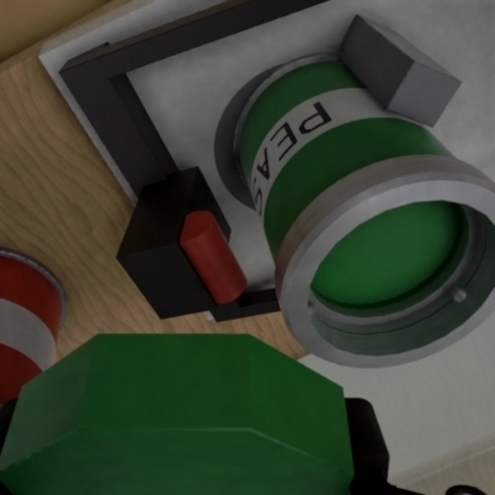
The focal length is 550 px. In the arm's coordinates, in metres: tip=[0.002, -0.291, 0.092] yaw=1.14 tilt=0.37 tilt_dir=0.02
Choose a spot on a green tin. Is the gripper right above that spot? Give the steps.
Green tin: pixel (345, 177)
Spot straight below the gripper: (175, 296)
Error right in the image: about 0.035 m
Error up in the image: about 0.047 m
Image right, in the arm's axes = (cos(yaw), sin(yaw)) = (cos(1.14), sin(1.14)) = (0.418, 0.909)
Image up, in the arm's axes = (-sin(yaw), cos(yaw)) = (-0.909, 0.418)
Move = error right * image right + error up * image up = 0.035 * (0.418, 0.909) + 0.047 * (-0.909, 0.418) = (-0.028, 0.051) m
Goal = tip + move = (0.002, -0.291) + (-0.028, 0.051) = (-0.026, -0.240) m
Length of the move = sqrt((-0.028)^2 + 0.051^2) = 0.058 m
Lined up (within 0.02 m)? 0.058 >= 0.02, so no
